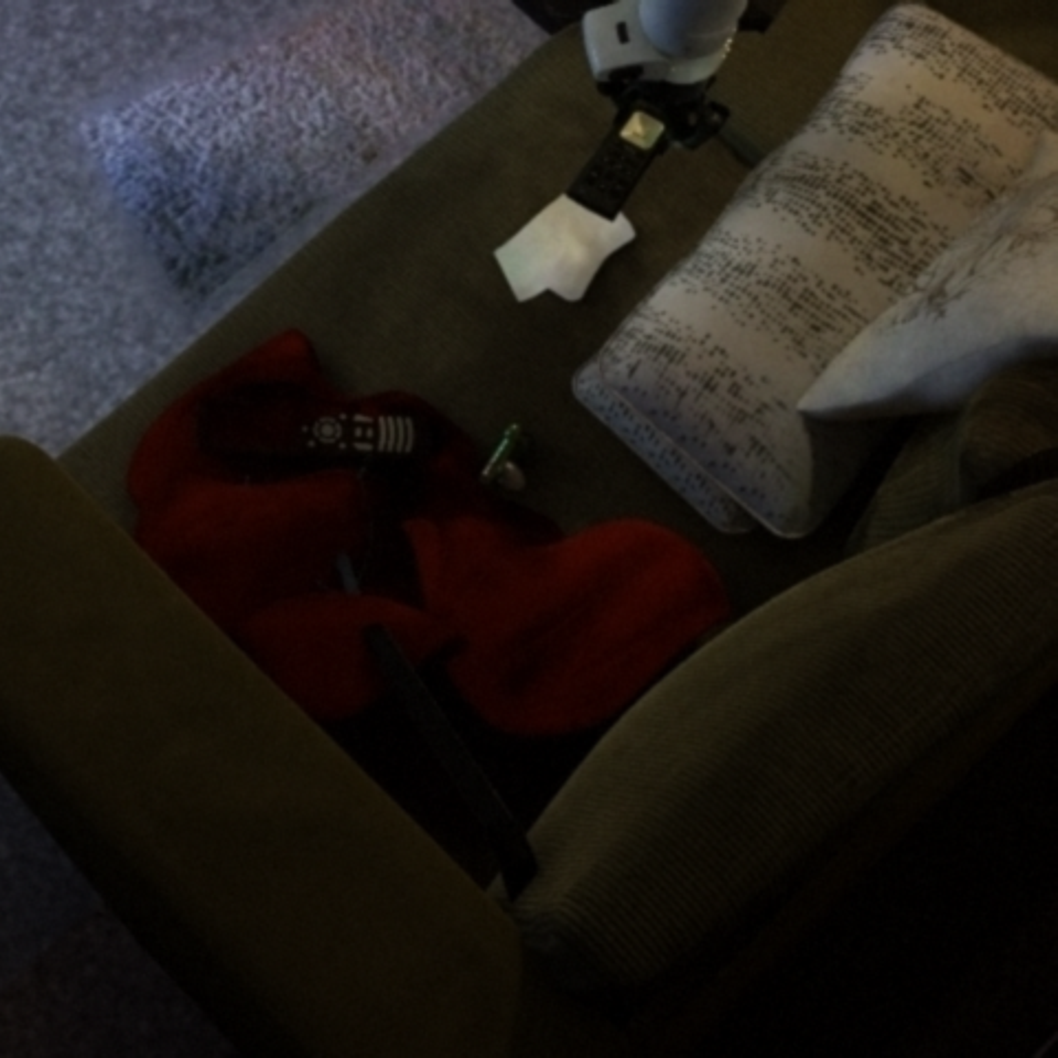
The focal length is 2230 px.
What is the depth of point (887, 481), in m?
2.125
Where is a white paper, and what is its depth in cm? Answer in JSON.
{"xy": [558, 254], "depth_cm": 233.7}
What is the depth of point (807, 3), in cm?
242.8
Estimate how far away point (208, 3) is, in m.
2.940
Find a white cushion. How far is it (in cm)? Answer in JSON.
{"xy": [981, 292], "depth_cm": 192.0}
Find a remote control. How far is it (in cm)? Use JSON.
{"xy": [400, 433], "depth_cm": 220.9}
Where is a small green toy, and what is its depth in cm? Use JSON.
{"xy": [512, 435], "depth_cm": 221.4}
